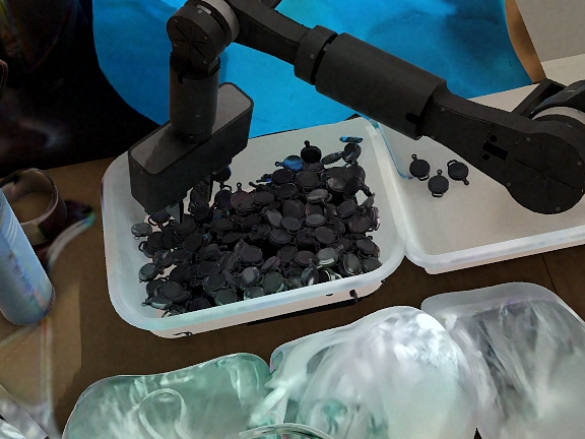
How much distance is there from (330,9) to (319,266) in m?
0.37

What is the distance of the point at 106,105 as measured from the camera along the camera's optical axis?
1353 millimetres

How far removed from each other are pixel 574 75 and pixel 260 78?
1.276ft

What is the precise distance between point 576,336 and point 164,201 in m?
0.47

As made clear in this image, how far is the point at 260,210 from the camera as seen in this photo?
129.3 centimetres

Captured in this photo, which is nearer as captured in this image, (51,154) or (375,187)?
(375,187)

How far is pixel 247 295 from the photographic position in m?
1.20

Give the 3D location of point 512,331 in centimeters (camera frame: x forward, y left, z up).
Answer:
(115.9, -23.9, -12.2)

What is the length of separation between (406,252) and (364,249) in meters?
0.06

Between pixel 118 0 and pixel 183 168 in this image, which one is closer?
pixel 183 168

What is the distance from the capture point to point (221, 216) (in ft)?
4.23

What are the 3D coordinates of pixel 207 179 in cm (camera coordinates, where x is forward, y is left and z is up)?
(120.5, 9.6, 4.5)

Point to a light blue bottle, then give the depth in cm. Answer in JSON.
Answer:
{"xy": [4, 238], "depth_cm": 112.8}

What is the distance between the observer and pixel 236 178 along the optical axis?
1.34 meters

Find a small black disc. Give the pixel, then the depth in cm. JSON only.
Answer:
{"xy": [175, 295], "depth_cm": 122.8}

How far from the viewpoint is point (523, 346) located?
114.7 cm

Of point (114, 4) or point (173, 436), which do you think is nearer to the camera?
point (173, 436)

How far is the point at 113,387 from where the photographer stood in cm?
113.1

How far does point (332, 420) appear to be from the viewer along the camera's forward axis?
1092 millimetres
